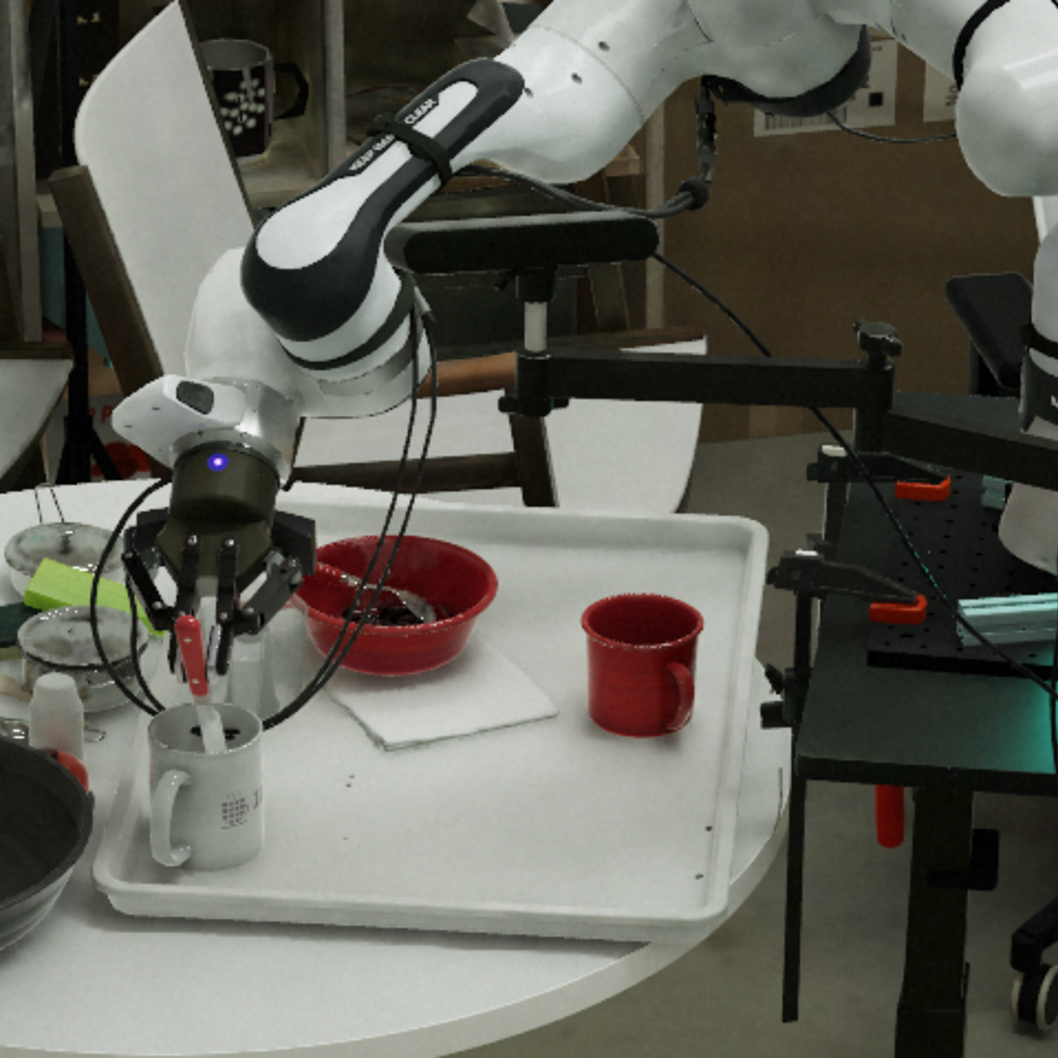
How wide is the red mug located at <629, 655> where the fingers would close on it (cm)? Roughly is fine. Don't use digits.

eight centimetres

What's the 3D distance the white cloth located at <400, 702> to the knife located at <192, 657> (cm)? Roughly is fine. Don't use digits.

thirty-seven centimetres

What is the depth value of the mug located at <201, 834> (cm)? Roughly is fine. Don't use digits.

three hundred eighty-six centimetres

